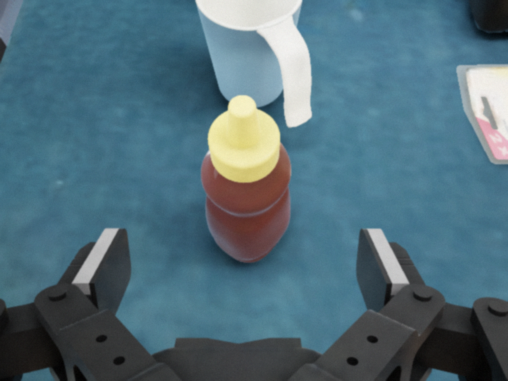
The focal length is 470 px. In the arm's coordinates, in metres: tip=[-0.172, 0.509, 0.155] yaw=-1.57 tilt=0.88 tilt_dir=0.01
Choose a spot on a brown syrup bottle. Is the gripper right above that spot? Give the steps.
Brown syrup bottle: pixel (244, 237)
Where the gripper would land: (251, 329)
Gap right in the image ≈ -0.003 m
Gap up in the image ≈ 0.049 m
Image right, in the arm's axes = (cos(yaw), sin(yaw)) = (cos(-1.57), sin(-1.57)) = (0.001, -1.000)
Image up, in the arm's axes = (-sin(yaw), cos(yaw)) = (1.000, 0.001)
Move = gap right * image right + gap up * image up = -0.003 * (0.001, -1.000) + 0.049 * (1.000, 0.001) = (0.049, 0.003) m
Target = tip + move = (-0.172, 0.509) + (0.049, 0.003) = (-0.123, 0.512) m
Length of the move = sqrt(0.049^2 + 0.003^2) = 0.049 m
Lined up (within 0.02 m)? 0.049 >= 0.02, so no
